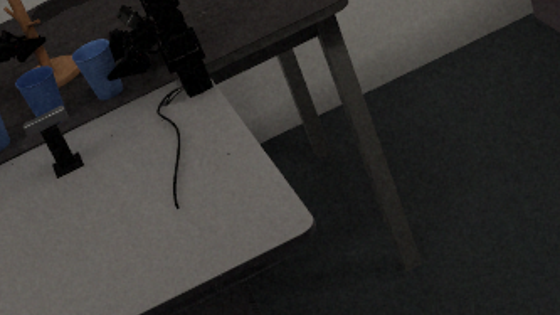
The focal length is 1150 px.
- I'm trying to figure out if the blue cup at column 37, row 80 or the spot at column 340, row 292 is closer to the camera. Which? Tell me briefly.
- Going with the blue cup at column 37, row 80.
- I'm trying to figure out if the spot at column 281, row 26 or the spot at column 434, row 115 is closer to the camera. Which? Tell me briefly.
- Going with the spot at column 281, row 26.
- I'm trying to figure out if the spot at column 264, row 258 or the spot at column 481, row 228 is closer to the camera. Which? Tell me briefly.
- Going with the spot at column 264, row 258.
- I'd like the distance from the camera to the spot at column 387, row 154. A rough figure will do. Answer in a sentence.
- It's about 3.4 m away.
